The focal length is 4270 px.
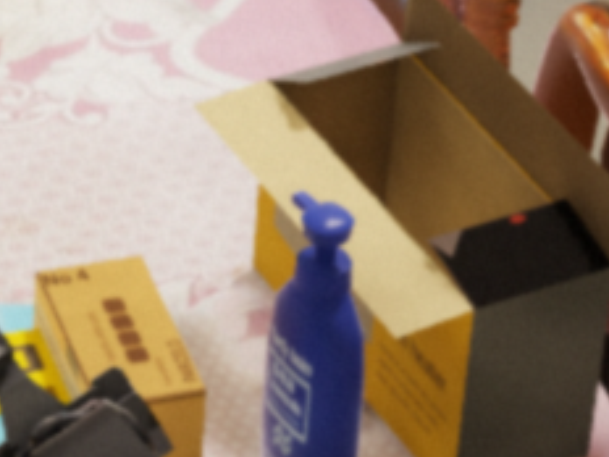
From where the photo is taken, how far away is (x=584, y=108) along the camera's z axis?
324.9 cm

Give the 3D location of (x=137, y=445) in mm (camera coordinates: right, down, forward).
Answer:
(-104, 135, 2652)

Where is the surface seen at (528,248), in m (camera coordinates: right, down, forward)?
(0.157, 0.014, 3.001)

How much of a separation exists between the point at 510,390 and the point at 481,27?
54.1 cm

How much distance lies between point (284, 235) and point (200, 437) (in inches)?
9.27

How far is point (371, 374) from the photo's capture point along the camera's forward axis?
312.4 centimetres

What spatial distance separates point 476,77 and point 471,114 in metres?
0.03

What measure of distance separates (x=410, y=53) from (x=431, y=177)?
0.10 m

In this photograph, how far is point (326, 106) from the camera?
319.7 centimetres

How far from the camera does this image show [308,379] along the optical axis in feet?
9.68

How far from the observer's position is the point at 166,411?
9.808 feet

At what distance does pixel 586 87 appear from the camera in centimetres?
323.3

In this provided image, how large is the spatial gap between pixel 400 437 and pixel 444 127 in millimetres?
237

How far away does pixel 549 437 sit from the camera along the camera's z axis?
121.12 inches

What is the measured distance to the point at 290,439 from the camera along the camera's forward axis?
117.96 inches

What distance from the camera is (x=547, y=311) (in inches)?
117.89

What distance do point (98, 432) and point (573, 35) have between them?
683mm

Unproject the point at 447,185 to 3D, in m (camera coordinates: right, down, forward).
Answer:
(0.107, -0.032, 3.191)
